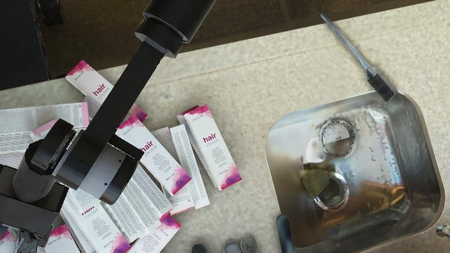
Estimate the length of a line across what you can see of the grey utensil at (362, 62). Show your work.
Real span ≈ 24.9 cm
Endpoints: (320, 14), (392, 97)
Apparent span = √((392 − 320)² + (97 − 14)²) = 110 px
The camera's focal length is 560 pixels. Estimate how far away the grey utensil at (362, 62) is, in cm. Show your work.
Depth = focal length × real span / apparent span = 560 × 24.9 / 110 = 126.8 cm
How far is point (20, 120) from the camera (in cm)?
97.7
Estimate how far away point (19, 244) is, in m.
0.87
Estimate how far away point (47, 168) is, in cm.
65.3
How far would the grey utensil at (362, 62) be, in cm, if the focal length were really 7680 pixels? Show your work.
Depth = focal length × real span / apparent span = 7680 × 24.9 / 110 = 1738.5 cm
